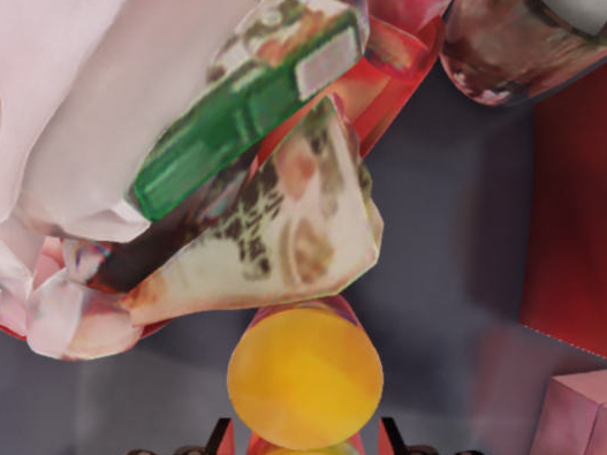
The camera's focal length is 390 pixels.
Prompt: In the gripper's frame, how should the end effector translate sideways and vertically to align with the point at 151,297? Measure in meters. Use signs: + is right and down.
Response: -0.086, -0.063

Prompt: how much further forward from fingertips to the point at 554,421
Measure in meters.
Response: 0.055

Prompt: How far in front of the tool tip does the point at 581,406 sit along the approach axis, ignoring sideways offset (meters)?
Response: 0.029

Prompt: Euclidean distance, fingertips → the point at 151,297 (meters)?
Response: 0.109

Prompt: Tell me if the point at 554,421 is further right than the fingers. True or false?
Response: true

